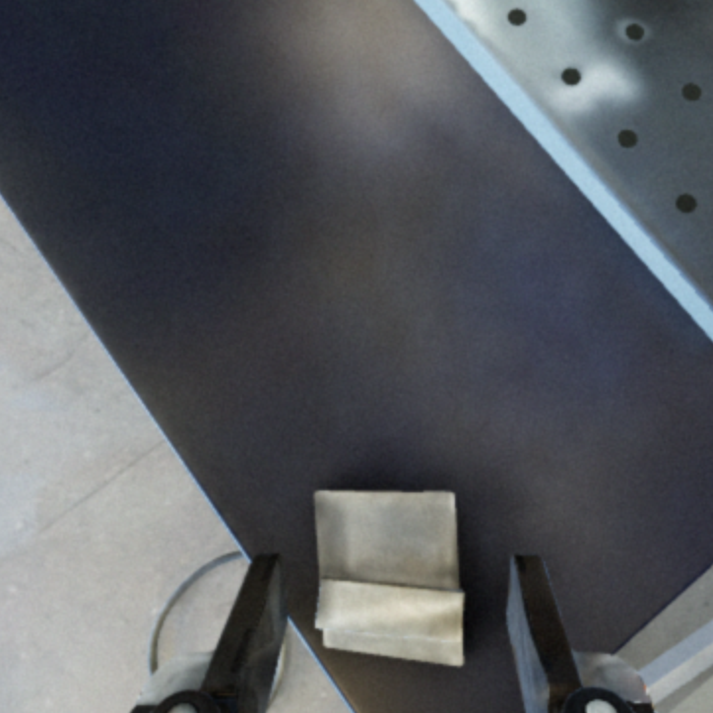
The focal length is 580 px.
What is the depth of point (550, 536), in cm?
16.0
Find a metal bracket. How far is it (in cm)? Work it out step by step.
Position in the image: (402, 601)
Opposite edges: (389, 490), (389, 655)
Apparent size = 655 - 490 = 165 px
Actual size: about 4.2 cm
Depth = focal length * actual size / apparent size = 580 * 4.2 / 165 = 14.8 cm
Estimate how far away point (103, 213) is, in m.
0.18
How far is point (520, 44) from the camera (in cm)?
17.6
